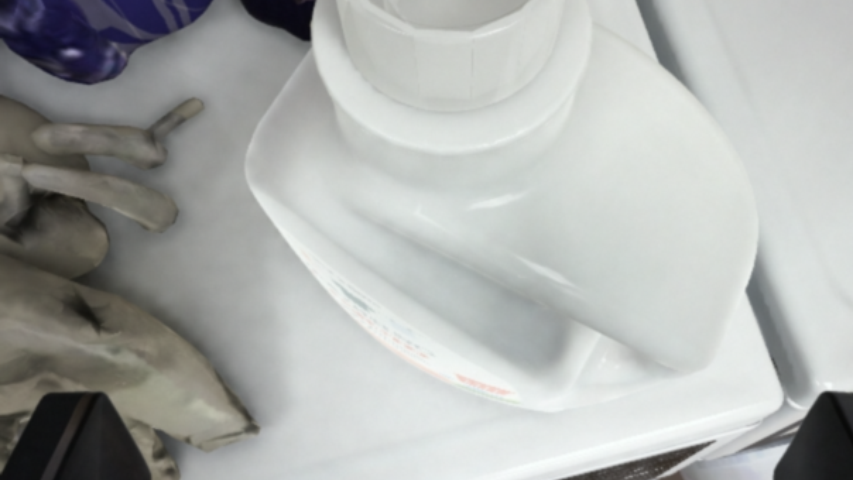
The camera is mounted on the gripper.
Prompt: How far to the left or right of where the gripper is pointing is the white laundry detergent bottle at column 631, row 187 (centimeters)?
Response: right: 4.3

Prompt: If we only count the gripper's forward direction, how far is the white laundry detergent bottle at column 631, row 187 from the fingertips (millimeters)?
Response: 72

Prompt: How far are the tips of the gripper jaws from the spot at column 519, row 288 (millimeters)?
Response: 70

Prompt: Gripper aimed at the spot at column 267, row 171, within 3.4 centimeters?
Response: No.

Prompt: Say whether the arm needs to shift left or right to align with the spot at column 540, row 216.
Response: right

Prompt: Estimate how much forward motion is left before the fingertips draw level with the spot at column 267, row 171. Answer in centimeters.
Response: 9.2

